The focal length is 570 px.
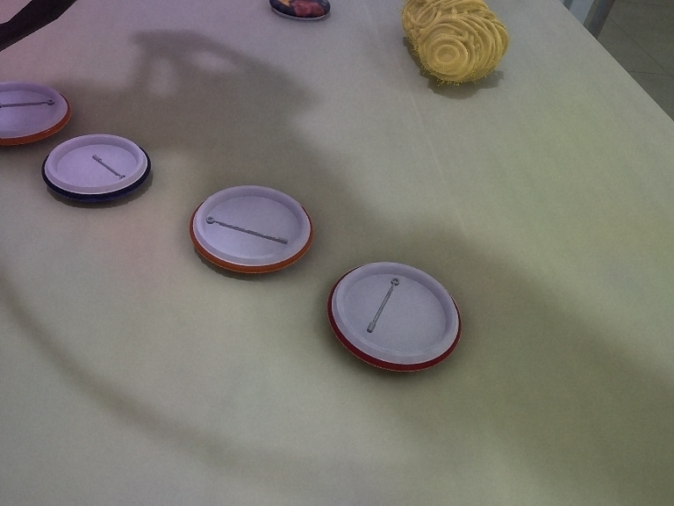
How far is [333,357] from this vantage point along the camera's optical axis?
198 mm

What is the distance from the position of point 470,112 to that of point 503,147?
1.42 inches

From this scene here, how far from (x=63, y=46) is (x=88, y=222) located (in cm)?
15.8

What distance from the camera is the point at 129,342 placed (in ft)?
0.628

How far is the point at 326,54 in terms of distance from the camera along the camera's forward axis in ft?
1.206

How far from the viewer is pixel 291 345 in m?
0.199

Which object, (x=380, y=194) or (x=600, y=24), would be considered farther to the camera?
(x=600, y=24)

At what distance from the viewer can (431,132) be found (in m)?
0.315

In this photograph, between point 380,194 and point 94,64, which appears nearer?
point 380,194

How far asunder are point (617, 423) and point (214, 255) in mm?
156

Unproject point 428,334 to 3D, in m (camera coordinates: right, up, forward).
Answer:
(0.033, -0.029, 0.205)

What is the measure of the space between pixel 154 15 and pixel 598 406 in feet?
1.137

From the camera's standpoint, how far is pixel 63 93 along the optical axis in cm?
29.3

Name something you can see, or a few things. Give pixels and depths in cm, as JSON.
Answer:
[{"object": "round brooch", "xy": [395, 312], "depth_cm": 21.0}]

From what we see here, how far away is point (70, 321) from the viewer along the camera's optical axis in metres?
0.194

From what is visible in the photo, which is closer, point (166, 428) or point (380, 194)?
point (166, 428)

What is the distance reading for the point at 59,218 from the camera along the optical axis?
22.9 cm

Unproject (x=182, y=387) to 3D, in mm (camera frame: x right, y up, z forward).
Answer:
(-50, -43, 182)
